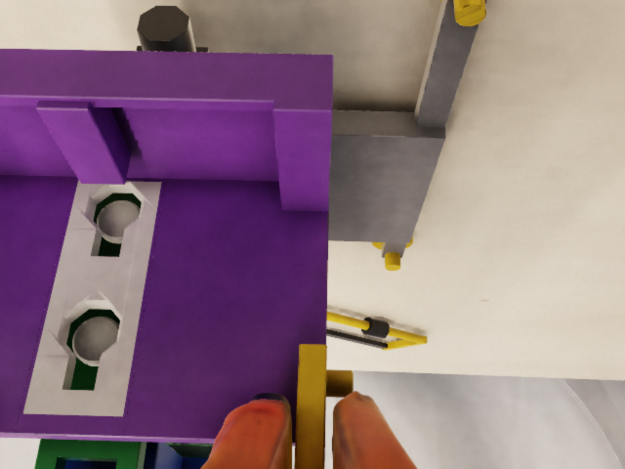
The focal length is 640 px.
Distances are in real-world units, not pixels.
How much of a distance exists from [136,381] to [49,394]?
17mm

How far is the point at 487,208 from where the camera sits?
34.3 cm

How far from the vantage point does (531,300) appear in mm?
470

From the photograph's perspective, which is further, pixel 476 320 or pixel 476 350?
pixel 476 350

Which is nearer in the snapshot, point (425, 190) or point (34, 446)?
point (425, 190)

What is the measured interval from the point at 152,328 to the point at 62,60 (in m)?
0.06

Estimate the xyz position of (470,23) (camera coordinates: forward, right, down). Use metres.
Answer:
(0.192, 0.047, -0.063)

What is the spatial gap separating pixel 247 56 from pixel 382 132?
136 millimetres

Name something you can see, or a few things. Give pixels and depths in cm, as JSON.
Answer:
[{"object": "large grey platform", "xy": [370, 193], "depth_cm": 29.5}]

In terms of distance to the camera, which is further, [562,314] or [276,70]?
[562,314]

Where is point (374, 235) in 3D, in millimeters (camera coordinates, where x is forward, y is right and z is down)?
(335, 32, 1)

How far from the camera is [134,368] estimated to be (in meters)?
0.13

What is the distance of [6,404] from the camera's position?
12.8cm

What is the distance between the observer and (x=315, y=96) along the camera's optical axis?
0.388 ft

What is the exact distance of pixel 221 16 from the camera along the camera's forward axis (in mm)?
222

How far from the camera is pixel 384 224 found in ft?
1.06

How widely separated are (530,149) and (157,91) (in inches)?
8.45

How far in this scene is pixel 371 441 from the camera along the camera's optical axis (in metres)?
0.10
